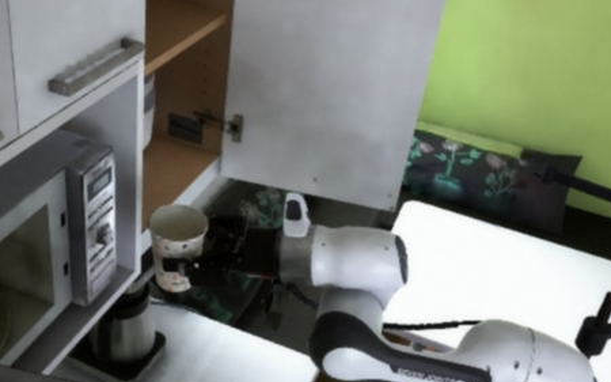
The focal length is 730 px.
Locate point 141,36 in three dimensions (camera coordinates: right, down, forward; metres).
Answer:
(-0.239, -0.226, 1.047)

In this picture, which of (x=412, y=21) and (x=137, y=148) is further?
(x=412, y=21)

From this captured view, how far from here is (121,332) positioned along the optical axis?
1663 mm

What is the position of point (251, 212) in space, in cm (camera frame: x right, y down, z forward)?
(-19.5, 7.9, 263.9)

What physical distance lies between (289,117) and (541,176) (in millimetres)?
669

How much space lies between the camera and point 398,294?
2.400 meters

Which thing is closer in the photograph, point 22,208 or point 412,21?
point 22,208

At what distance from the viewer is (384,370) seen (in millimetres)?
997

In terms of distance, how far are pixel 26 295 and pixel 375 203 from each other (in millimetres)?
750

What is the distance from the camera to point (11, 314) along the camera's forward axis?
42.92 inches

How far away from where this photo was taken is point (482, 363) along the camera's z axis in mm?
1023

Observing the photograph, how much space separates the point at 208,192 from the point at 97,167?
5.117 feet

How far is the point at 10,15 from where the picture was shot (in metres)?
0.762

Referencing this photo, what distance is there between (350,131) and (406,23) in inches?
9.94

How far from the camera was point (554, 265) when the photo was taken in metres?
2.653

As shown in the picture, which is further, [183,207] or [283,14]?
[283,14]

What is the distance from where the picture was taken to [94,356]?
5.653 feet
